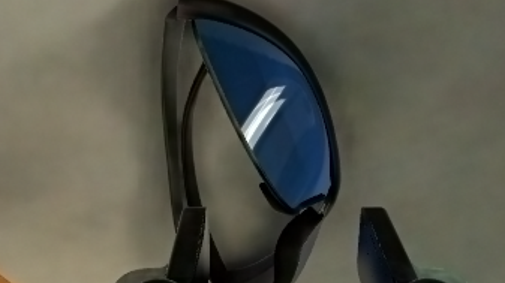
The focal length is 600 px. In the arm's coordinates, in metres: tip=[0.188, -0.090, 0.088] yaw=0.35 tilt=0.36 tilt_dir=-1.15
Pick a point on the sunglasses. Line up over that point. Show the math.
Sunglasses: pixel (286, 101)
Where the gripper would land: (281, 213)
Error right in the image ≈ 0.001 m
Error up in the image ≈ 0.030 m
Image right, in the arm's axes = (cos(yaw), sin(yaw)) = (cos(0.35), sin(0.35)) = (0.939, 0.343)
Image up, in the arm's axes = (-sin(yaw), cos(yaw)) = (-0.343, 0.939)
Move = error right * image right + error up * image up = 0.001 * (0.939, 0.343) + 0.030 * (-0.343, 0.939) = (-0.009, 0.029) m
New position = tip + move = (0.188, -0.090) + (-0.009, 0.029) = (0.179, -0.061) m
Length of the move = sqrt((-0.009)^2 + 0.029^2) = 0.030 m
Already lined up (within 0.02 m)? 0.030 >= 0.02, so no
